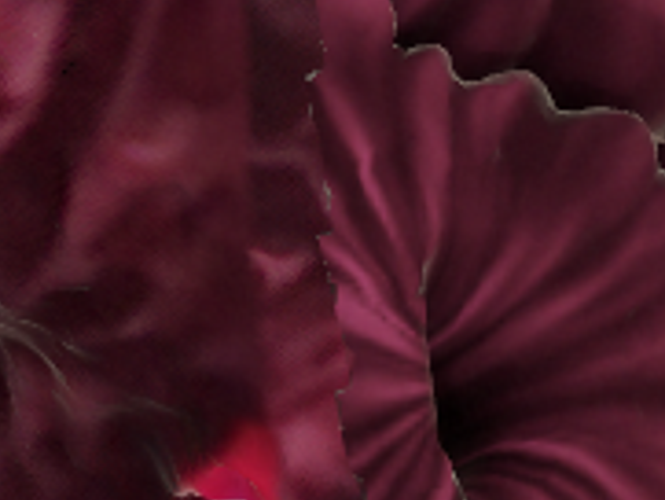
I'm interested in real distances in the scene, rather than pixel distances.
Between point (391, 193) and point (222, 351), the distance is 1 in.
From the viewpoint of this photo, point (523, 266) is 7 in away.
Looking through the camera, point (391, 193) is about 7 in away.
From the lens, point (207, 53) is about 6 in away.
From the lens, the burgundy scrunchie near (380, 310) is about 6 in away.
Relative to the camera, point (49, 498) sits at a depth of 7 in.
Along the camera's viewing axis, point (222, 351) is 6 in out.
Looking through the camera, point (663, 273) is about 7 in away.
